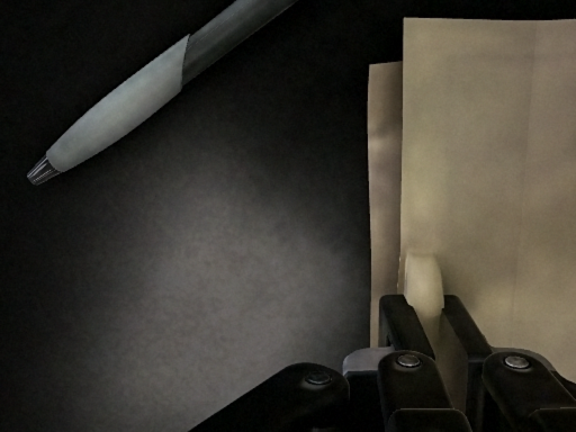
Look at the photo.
If you stretched a string from the pen at (169, 64) straight to pixel (149, 223), how long would it be (millimetres)? Answer in a sentence.
Between the pen at (169, 64) and pixel (149, 223), the distance is 46 mm.
Order pixel (496, 429) and the pen at (169, 64) by distance to the camera: which is closest? Answer in a sentence.
In the depth comparison of pixel (496, 429) and the pen at (169, 64), the closer one is pixel (496, 429).
distance from camera to pixel (149, 223) (millimetres)? Answer in a sentence.
The camera is separated from pixel (149, 223) by 174 mm.
If you stretched a string from pixel (510, 110) straight to pixel (496, 429), how long would it be (millimetres)? Answer in a sentence.
The actual distance between pixel (510, 110) and pixel (496, 429) is close to 81 mm.
Estimate the camera's range to pixel (47, 20). [millimetres] Answer in a sentence.
Looking through the camera, pixel (47, 20) is about 161 mm away.
Where along the depth axis is pixel (510, 110), counting from the camera (millimetres)? Answer in a sentence.
Measured from the camera, pixel (510, 110) is 159 mm away.
Estimate how far pixel (37, 25) lies from pixel (379, 74) in the physical scene. [millimetres] Answer in a sentence.
The vector from pixel (379, 74) to pixel (37, 25) has a length of 90 mm.
Give me the range from the camera to pixel (37, 25). [millimetres] Answer in a sentence.
The distance between the lens and pixel (37, 25) is 161 mm.
